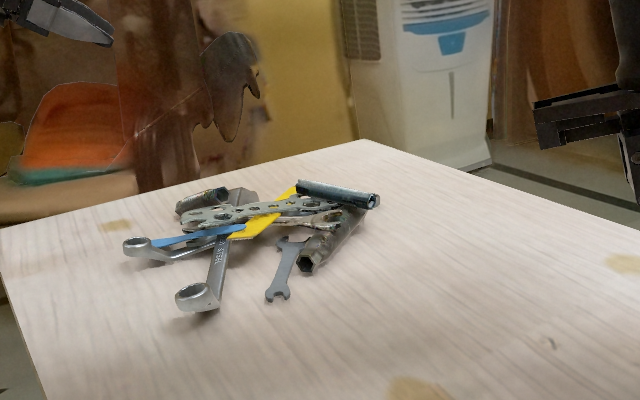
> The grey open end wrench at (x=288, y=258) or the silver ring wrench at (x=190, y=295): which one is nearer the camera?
the silver ring wrench
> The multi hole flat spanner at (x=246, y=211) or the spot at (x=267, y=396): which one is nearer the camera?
the spot at (x=267, y=396)
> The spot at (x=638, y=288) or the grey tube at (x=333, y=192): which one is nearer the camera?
the spot at (x=638, y=288)
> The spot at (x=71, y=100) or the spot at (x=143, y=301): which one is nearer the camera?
the spot at (x=143, y=301)
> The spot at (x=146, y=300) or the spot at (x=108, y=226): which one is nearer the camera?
the spot at (x=146, y=300)
